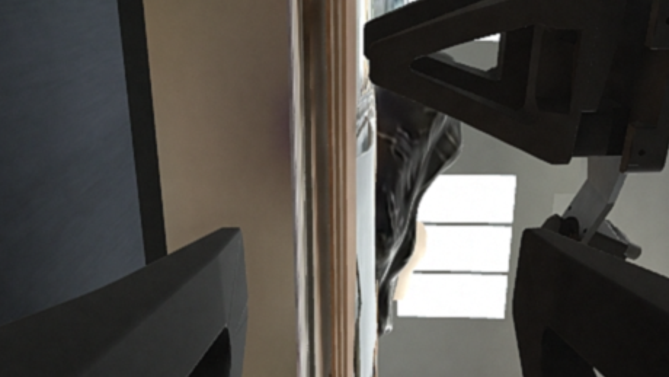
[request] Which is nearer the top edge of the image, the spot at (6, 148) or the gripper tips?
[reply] The spot at (6, 148) is closer to the top edge than the gripper tips.
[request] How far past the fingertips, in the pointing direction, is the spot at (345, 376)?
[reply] Roughly 4.8 cm ahead of the tips.
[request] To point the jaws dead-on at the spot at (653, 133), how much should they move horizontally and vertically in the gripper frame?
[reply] The in-plane displacement from the gripper axis to the spot at (653, 133) amounts to 9.9 cm right and 4.0 cm down.
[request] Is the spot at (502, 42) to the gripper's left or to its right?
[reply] The spot at (502, 42)? right.
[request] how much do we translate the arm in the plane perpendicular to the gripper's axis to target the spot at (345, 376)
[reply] 0.5 cm left and 6.5 cm down should do it.
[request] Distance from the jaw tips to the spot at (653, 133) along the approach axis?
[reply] 13.9 cm more.
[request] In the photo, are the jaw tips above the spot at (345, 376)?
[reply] Yes.
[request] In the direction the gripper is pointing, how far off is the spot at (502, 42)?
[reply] 21.2 cm in the pointing direction.
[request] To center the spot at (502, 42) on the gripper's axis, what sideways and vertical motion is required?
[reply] To center the spot at (502, 42) on the tool axis, the gripper moves 6.1 cm right and 3.0 cm down.
